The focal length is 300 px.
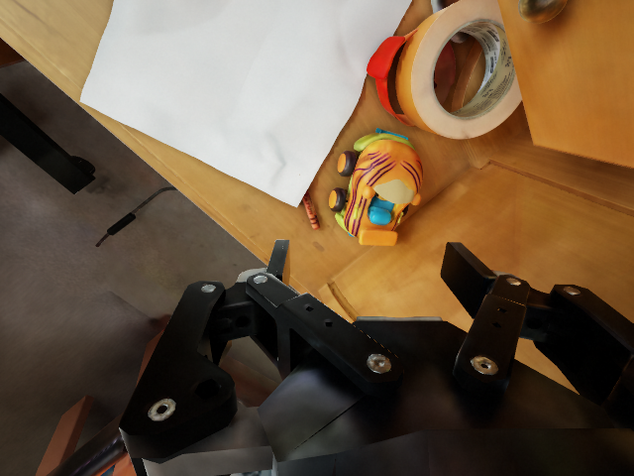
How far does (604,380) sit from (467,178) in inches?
13.33

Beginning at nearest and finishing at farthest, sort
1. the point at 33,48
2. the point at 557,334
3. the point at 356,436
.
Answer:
the point at 356,436 → the point at 557,334 → the point at 33,48

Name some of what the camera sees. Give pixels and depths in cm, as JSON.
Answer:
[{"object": "tape roll", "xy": [429, 113], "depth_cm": 29.4}, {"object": "orange crayon", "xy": [311, 216], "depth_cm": 36.6}, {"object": "orange toy car", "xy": [393, 174], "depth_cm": 31.1}]

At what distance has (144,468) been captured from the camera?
0.232 ft

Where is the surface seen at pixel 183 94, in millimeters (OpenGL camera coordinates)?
(-121, 130, -277)

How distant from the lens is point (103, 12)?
23.8 centimetres

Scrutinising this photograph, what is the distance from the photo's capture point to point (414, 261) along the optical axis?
361 millimetres

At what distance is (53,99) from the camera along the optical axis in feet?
2.690

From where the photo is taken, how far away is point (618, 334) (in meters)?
0.091

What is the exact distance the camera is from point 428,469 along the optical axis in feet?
0.121

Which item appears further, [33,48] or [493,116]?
[493,116]

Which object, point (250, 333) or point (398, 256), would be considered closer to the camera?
point (250, 333)

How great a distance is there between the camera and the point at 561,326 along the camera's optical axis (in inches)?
4.52

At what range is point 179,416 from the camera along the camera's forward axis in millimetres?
65

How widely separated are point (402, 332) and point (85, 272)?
50.48 inches

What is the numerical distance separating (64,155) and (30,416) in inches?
48.13

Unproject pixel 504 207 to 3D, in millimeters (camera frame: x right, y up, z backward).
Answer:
(206, 33, -333)

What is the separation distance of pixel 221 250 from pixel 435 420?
1.165 meters
